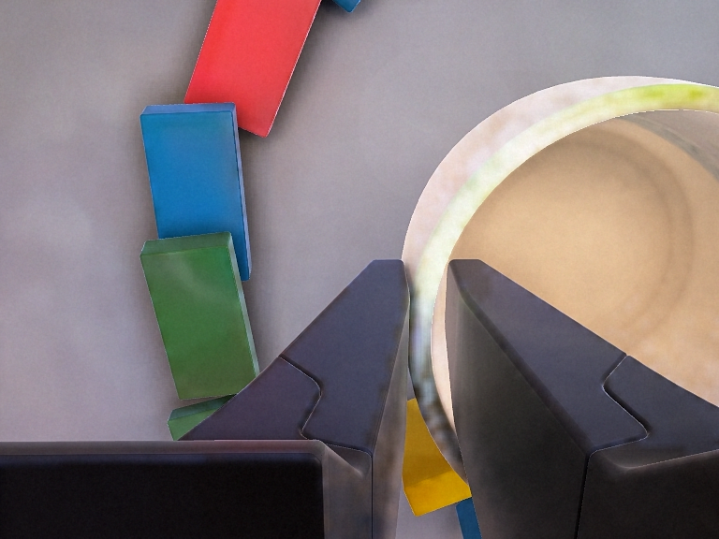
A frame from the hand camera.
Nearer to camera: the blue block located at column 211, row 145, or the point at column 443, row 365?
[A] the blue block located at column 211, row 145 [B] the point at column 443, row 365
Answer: B
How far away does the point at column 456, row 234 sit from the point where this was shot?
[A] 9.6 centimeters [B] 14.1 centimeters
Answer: A
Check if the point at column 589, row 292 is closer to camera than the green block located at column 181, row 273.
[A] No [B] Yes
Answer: B
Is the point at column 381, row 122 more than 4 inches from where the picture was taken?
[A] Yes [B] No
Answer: A
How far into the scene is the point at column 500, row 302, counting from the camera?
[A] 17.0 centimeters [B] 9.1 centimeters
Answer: B
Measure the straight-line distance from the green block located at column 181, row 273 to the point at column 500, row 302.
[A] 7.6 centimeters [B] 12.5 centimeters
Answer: B
